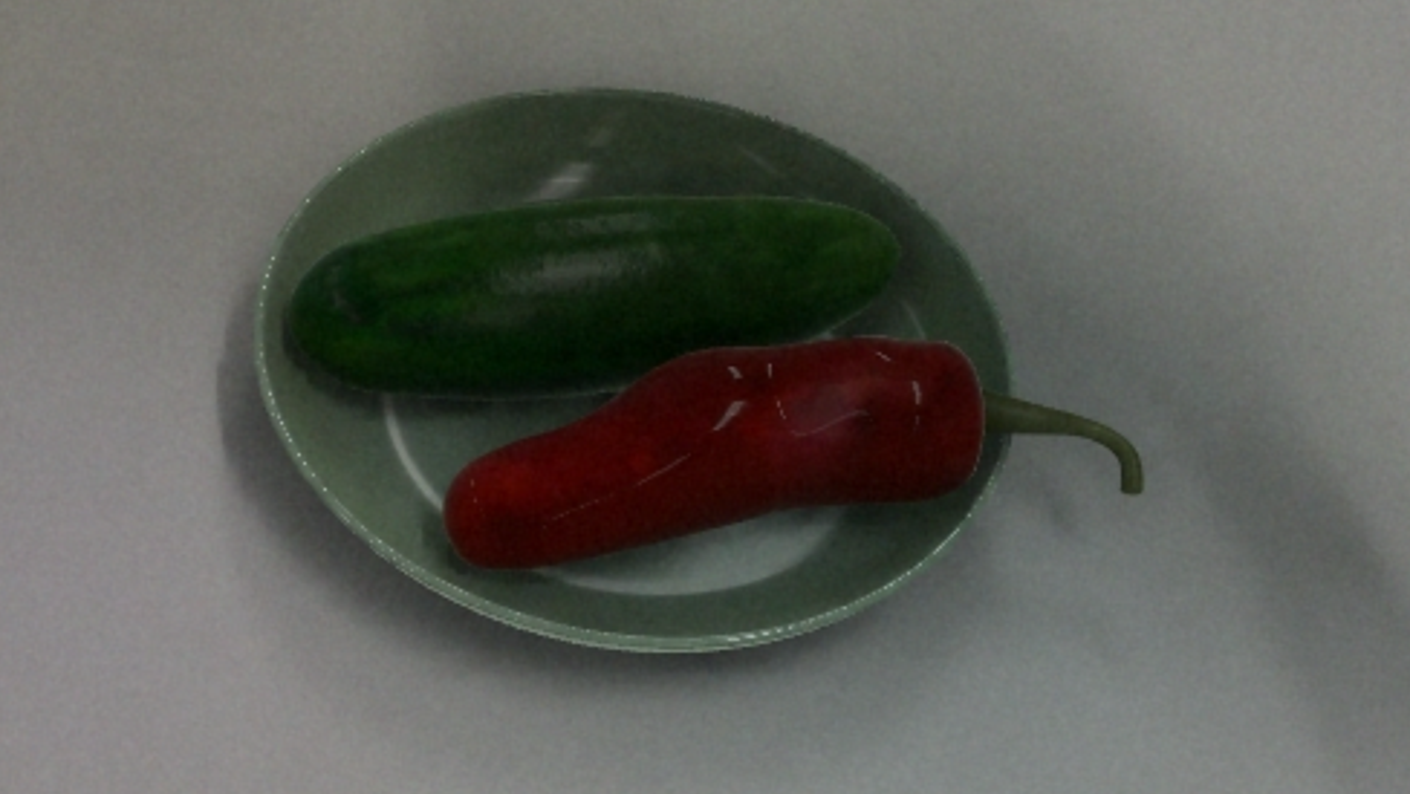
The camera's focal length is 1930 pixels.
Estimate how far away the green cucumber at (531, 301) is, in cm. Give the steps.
True size ≈ 16.4 cm
Opposite edges: (289, 326), (898, 265)
Apparent size = √((898 − 289)² + (326 − 265)²) = 612 px
Depth = focal length × true size ÷ apparent size = 1930 × 16.4 ÷ 612 = 51.7 cm
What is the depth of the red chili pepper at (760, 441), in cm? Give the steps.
True size ≈ 15.1 cm
Opposite edges: (451, 479), (1044, 407)
Apparent size = √((1044 − 451)² + (479 − 407)²) = 597 px
Depth = focal length × true size ÷ apparent size = 1930 × 15.1 ÷ 597 = 48.8 cm
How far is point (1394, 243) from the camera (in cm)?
64.3
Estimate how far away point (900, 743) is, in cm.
47.0
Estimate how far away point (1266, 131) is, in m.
0.670
